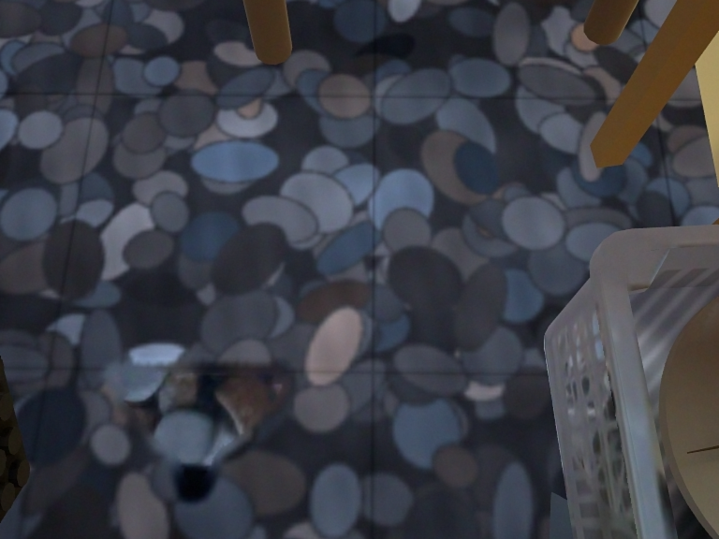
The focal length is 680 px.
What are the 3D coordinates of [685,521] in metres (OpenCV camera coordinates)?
(0.203, 0.157, 0.425)

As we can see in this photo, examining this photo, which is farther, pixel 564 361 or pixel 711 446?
pixel 564 361

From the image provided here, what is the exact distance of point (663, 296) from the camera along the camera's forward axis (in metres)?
0.477

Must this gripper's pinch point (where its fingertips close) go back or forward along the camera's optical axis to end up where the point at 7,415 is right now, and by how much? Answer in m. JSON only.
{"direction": "back", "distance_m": 0.018}

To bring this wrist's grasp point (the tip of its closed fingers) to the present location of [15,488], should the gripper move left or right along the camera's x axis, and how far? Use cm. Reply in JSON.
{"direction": "left", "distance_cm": 4.7}

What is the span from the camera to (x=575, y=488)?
49.8 cm

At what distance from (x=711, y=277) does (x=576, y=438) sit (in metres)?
0.145

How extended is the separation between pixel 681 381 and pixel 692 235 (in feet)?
0.302

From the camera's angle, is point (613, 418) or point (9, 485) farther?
point (613, 418)

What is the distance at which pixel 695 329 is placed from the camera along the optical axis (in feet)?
1.445

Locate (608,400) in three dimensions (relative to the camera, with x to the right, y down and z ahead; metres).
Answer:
(0.153, 0.081, 0.419)

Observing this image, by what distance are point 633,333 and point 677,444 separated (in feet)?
0.267

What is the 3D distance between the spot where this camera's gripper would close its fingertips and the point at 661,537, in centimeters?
32.6

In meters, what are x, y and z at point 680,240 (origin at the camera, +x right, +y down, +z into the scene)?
(0.194, -0.017, 0.412)

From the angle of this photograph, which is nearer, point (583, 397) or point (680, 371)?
point (680, 371)

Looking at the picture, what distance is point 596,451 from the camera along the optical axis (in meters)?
0.447

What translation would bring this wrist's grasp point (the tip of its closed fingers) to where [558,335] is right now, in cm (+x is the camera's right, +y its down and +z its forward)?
(14.5, 4.0, 42.3)

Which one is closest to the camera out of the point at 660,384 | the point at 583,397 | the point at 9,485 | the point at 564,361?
the point at 9,485

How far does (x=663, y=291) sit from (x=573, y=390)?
9.4cm

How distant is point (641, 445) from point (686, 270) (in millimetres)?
137

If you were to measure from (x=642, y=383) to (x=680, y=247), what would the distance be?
0.089m

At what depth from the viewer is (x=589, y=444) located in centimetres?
46.1

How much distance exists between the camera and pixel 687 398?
42.5 centimetres

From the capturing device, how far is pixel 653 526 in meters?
0.356

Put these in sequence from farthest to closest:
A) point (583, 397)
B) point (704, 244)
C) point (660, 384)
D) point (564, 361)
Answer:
point (564, 361)
point (583, 397)
point (660, 384)
point (704, 244)

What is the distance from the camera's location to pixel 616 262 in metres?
0.408

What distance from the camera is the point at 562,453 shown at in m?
0.527
